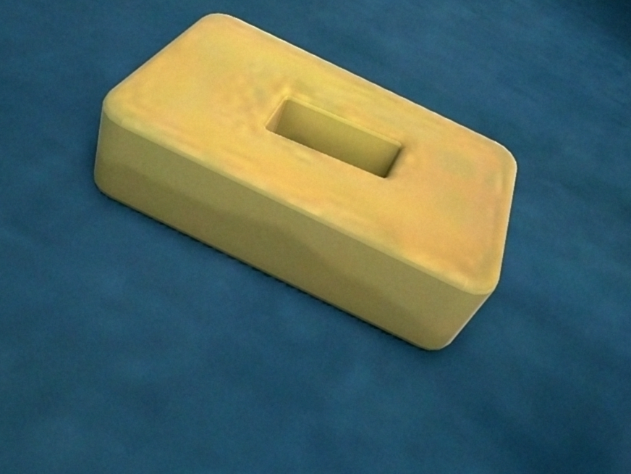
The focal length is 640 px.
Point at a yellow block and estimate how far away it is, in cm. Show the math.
Location: (247, 173)
Edges: (121, 81), (501, 265)
Apparent size = sqrt((501 - 121)^2 + (265 - 81)^2) = 422 px
True size: about 11.1 cm
Depth = focal length * true size / apparent size = 640 * 11.1 / 422 = 16.8 cm
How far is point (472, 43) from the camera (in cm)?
33.3
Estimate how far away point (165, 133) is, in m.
0.16
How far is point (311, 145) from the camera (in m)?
0.20
